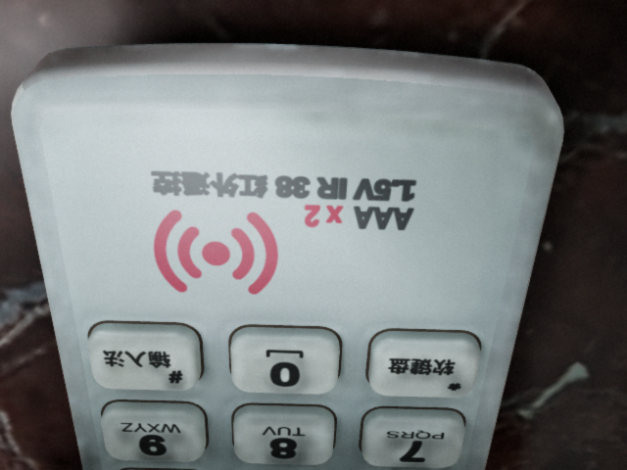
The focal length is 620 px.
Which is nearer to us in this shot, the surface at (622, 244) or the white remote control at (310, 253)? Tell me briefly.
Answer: The white remote control at (310, 253), it seems.
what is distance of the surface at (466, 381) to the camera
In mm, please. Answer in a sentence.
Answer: I'd say 63 millimeters.
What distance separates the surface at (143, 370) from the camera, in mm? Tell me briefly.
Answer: 62 millimeters or so.
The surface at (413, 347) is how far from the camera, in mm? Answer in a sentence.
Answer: Its depth is about 61 millimeters.
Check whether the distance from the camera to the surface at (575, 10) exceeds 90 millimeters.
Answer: nope
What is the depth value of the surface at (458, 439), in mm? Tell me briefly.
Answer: About 67 millimeters from the camera.
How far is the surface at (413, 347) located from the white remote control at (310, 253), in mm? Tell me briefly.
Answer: Approximately 14 millimeters.
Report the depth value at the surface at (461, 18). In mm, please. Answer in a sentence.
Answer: It's 69 millimeters away.
